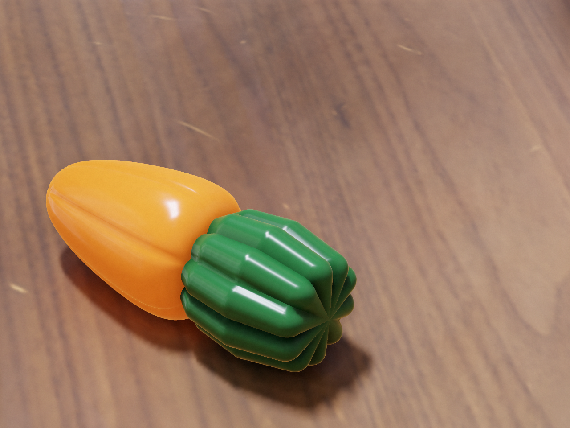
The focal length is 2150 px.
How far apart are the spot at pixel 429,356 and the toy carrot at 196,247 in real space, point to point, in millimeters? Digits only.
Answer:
72
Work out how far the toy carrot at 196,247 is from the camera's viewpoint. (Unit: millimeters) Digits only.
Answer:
563
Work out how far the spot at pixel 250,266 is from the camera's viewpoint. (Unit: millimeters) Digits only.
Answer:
552
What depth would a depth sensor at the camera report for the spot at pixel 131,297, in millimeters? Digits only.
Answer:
580
